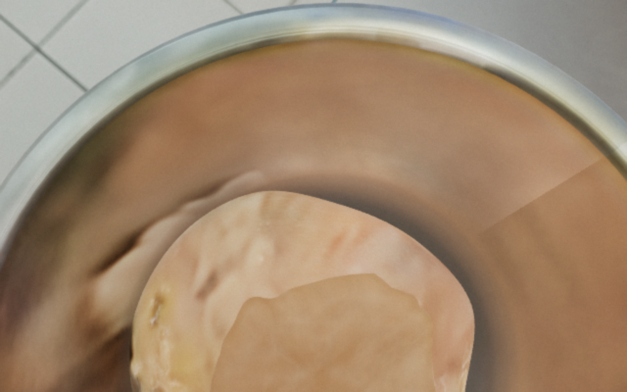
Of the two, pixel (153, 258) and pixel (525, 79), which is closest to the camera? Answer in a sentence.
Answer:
For pixel (153, 258) versus pixel (525, 79), closer to the camera is pixel (525, 79).
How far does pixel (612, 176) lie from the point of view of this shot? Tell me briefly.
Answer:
In camera coordinates, pixel (612, 176) has a depth of 144mm.
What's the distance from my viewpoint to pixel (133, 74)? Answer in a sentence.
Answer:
The distance from the camera to pixel (133, 74) comes out to 140mm.
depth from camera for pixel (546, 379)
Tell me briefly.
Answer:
The camera is separated from pixel (546, 379) by 182mm.
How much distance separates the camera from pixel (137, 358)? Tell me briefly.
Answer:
Pixel (137, 358) sits 182mm from the camera.
